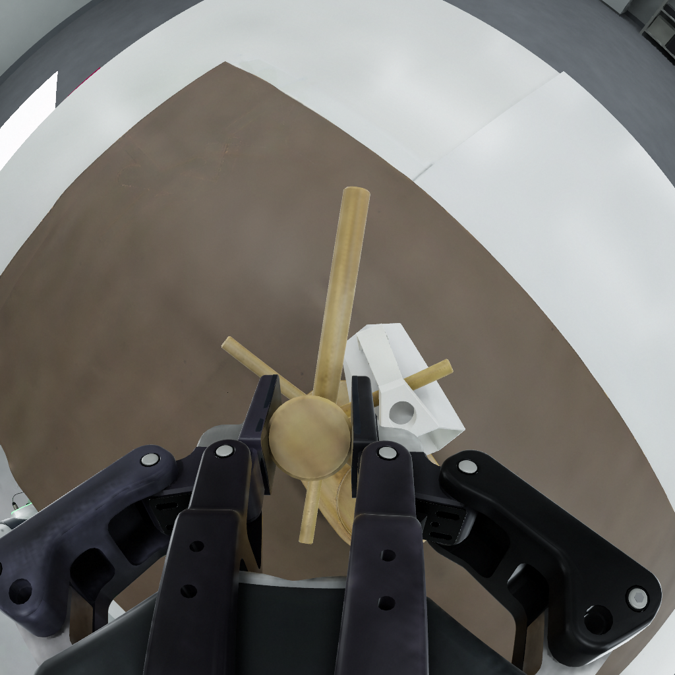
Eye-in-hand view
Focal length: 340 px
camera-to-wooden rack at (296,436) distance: 93 mm
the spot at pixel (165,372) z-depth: 409 mm
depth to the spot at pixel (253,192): 451 mm
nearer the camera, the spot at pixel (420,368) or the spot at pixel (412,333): the spot at pixel (420,368)
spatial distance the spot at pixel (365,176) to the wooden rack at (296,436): 448 mm
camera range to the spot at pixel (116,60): 520 mm
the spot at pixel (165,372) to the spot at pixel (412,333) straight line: 323 mm
